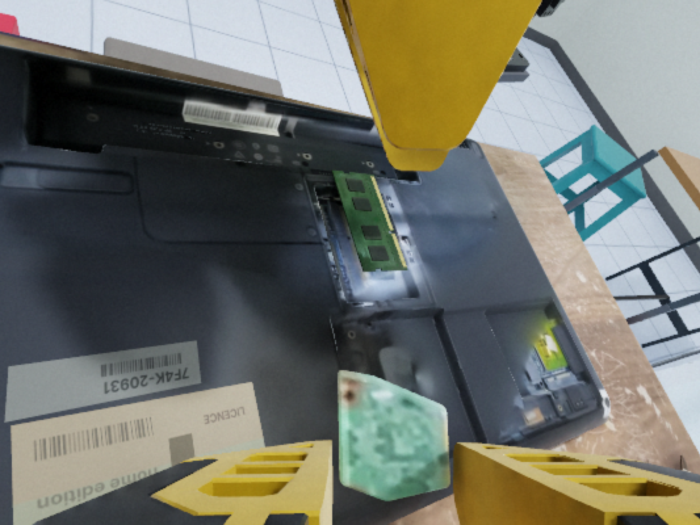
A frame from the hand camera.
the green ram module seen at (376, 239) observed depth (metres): 0.224
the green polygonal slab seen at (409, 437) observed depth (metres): 0.093
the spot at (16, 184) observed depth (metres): 0.152
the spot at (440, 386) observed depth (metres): 0.208
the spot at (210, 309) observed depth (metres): 0.163
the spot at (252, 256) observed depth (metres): 0.184
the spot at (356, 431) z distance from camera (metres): 0.093
